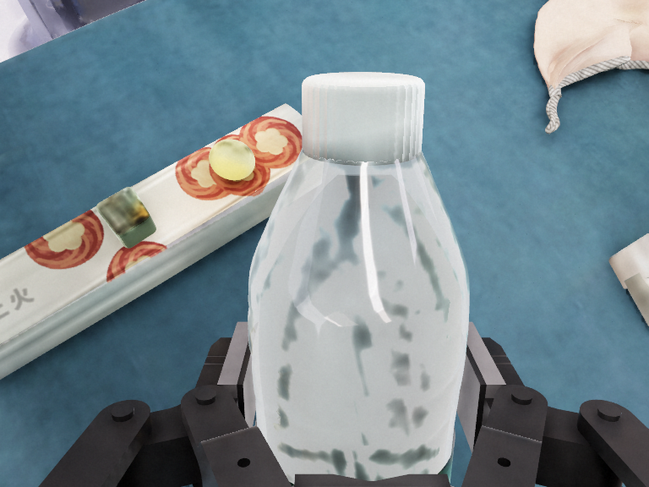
Seen from the camera, the spot at (76,466) lies at a depth of 112 millimeters.
In this image, the depth of the small green box seen at (132,229) is roughly 275 millimeters.
The spot at (455,9) has a depth from the camera of 426 millimeters.
Looking through the camera, the spot at (338,96) is about 124 millimeters away.
